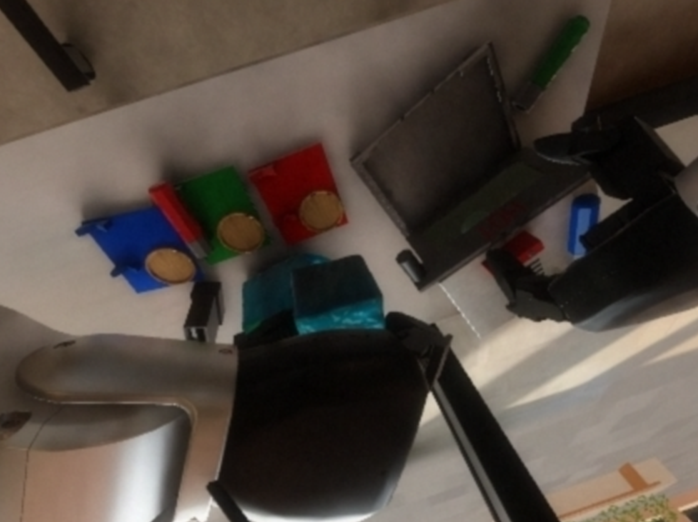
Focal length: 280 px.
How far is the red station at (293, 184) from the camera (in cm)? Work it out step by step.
True size: about 9.1 cm
Edge pixels: (283, 157), (313, 236)
Size in the image = sqrt((313 - 283)^2 + (236 - 157)^2) = 85 px
Depth = focal length * true size / size in the image = 280 * 9.1 / 85 = 30.0 cm
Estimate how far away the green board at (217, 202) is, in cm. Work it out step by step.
True size: about 9.0 cm
Edge pixels: (205, 173), (240, 254)
Size in the image = sqrt((240 - 205)^2 + (254 - 173)^2) = 88 px
Depth = focal length * true size / size in the image = 280 * 9.0 / 88 = 28.6 cm
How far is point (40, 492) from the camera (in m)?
0.066
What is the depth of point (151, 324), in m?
0.372
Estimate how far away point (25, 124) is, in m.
0.770
